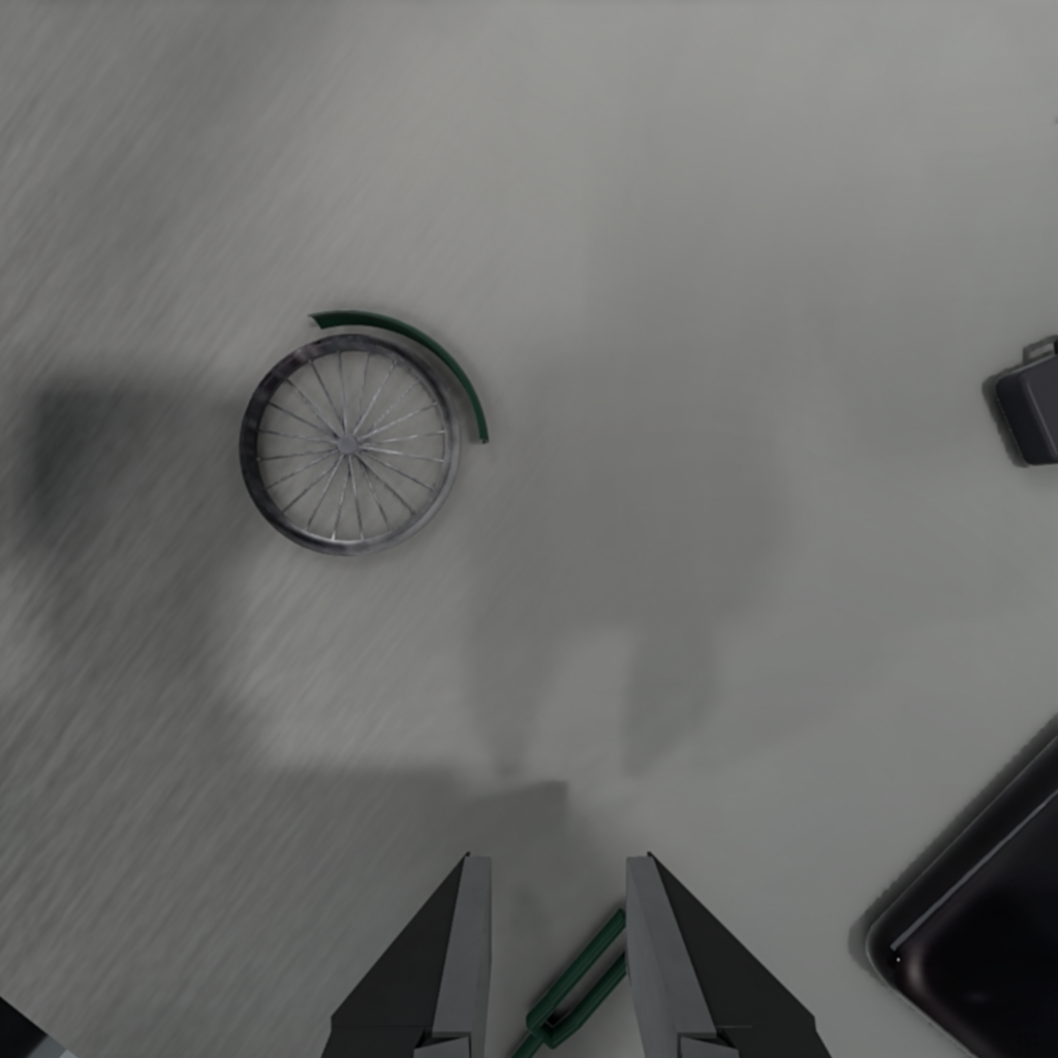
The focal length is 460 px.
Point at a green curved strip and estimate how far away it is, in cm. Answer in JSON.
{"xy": [369, 319], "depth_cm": 13.7}
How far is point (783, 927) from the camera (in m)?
0.14
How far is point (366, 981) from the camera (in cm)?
7.8
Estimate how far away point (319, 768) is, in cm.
14.3
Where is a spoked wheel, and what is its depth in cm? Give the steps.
Location: (319, 349)
Edges: (238, 445), (461, 445)
Size in the image = 461 - 238 = 223 px
Physical size ~ 6.7 cm
Depth = focal length * physical size / size in the image = 460 * 6.7 / 223 = 13.8 cm
